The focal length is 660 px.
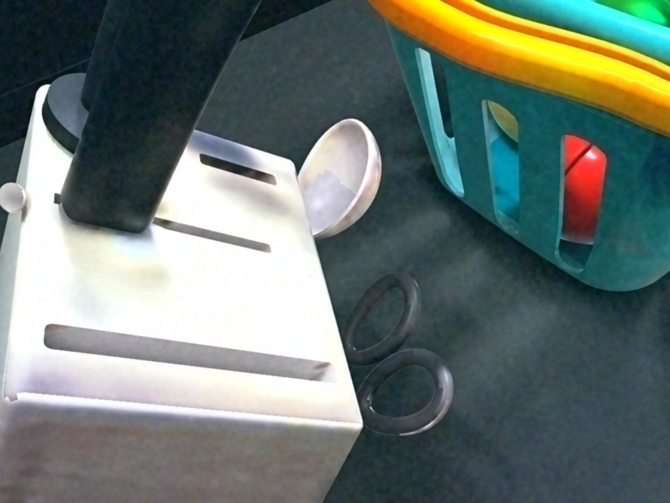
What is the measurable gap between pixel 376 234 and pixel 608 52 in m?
0.150

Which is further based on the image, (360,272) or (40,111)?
(360,272)

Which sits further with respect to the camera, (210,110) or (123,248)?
(210,110)

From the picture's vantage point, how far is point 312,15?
15.57 inches

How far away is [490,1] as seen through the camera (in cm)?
16.3

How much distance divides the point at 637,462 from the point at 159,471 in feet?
0.547

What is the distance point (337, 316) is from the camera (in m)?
0.258

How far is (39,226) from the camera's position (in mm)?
106

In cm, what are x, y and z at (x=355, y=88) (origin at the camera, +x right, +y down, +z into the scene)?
(1.1, -8.6, 34.8)

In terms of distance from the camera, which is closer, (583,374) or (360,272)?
(583,374)

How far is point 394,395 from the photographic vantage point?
23.5 cm

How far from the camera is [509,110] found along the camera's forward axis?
7.89 inches

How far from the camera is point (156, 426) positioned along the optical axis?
3.92 inches

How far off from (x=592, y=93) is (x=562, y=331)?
126mm

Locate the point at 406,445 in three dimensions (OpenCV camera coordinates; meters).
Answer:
(0.024, 0.065, 0.223)

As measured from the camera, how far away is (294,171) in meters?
0.157

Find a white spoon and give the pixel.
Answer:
(346, 196)

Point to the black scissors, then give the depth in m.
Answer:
(411, 312), 0.170 m

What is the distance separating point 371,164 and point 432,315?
0.343ft
